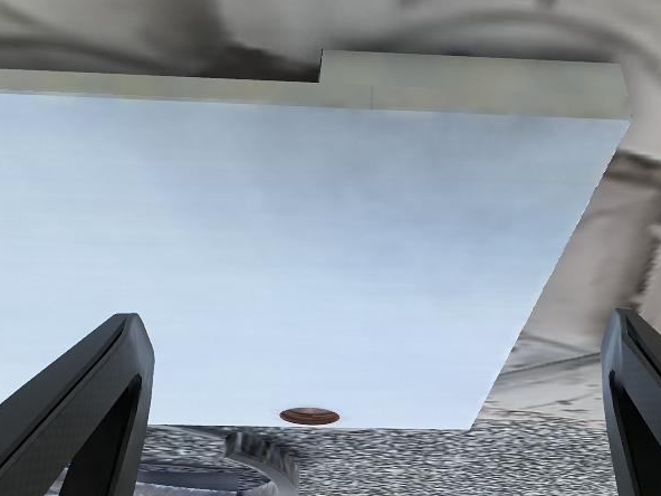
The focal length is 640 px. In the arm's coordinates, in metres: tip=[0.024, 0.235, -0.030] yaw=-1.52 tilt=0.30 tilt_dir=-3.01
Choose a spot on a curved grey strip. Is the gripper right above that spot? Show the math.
Curved grey strip: pixel (286, 488)
Going straight down, the gripper lands at: (379, 148)
Error right in the picture ≈ -0.086 m
Error up in the picture ≈ -0.395 m
Picture right, in the arm's axes = (cos(yaw), sin(yaw)) = (cos(-1.52), sin(-1.52)) = (0.051, -0.999)
Picture up, in the arm's axes = (-sin(yaw), cos(yaw)) = (0.999, 0.051)
Move = error right · picture right + error up · picture up = -0.086 · (0.051, -0.999) + (-0.395) · (0.999, 0.051) = (-0.399, 0.066) m
Target = tip + move = (0.024, 0.235) + (-0.399, 0.066) = (-0.375, 0.301) m
Length of the move = √((-0.399)² + 0.066²) = 0.404 m
Lined up (within 0.02 m)? 0.404 ≥ 0.02, so no
